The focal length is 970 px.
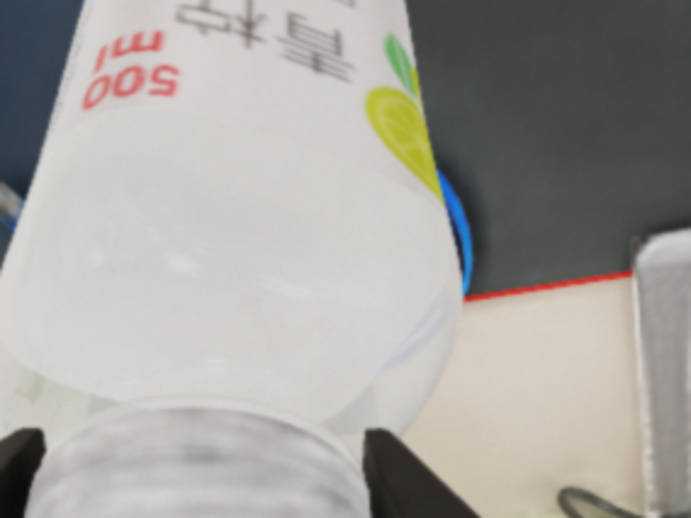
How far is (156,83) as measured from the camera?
0.12 m

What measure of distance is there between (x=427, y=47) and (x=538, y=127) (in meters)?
0.06

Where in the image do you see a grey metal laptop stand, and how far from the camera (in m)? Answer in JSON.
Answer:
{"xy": [680, 280], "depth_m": 0.402}

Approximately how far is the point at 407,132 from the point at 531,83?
0.696ft

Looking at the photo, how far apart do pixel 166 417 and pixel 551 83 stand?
10.49 inches

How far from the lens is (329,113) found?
12.9 cm

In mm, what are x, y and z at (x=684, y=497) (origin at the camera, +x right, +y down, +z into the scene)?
(170, 119, 513)

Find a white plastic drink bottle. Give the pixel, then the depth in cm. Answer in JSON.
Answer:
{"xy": [315, 307], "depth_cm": 10.9}

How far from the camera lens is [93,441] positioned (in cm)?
10.0

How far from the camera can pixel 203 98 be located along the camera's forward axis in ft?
0.39

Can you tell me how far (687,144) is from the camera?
0.36 metres

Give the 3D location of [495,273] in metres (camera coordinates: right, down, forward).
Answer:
(0.061, 0.005, 0.403)

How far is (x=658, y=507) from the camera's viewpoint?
1.703 ft

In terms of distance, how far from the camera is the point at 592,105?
0.35m

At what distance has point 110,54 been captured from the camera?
126mm

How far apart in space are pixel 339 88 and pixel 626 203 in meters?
0.27
